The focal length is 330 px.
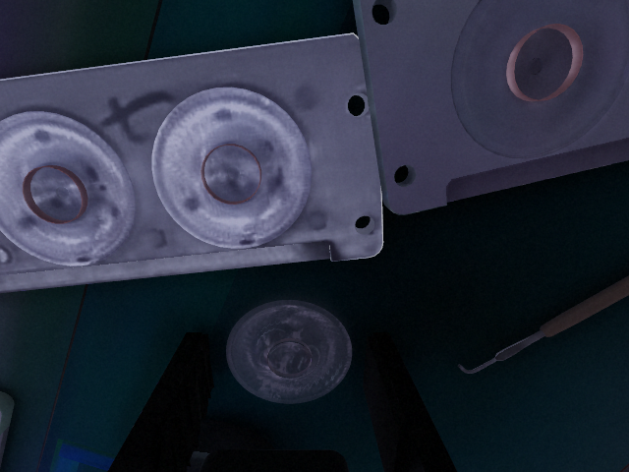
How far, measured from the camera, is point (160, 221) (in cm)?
11.5

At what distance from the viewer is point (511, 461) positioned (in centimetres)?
17.7

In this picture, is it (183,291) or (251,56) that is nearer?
(251,56)

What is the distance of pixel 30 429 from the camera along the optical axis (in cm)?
15.5

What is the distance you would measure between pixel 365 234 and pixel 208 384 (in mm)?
89

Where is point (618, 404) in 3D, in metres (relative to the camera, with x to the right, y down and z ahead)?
(0.146, 0.081, 0.167)

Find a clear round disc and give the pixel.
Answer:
(272, 364)

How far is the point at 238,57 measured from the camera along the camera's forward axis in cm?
10.0

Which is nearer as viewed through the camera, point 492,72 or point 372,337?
point 492,72

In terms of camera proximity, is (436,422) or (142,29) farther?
(436,422)

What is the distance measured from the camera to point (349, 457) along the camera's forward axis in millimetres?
172

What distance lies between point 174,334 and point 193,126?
8.8 cm

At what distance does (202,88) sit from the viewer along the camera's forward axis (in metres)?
0.102

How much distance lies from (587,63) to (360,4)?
0.073m

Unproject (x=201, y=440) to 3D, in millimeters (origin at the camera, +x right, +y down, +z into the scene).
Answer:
(-51, 92, 146)

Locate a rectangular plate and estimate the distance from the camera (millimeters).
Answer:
(228, 192), 115 millimeters

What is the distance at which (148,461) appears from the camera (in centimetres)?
8.6

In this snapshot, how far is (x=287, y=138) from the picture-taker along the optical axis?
110mm

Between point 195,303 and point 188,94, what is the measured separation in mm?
81
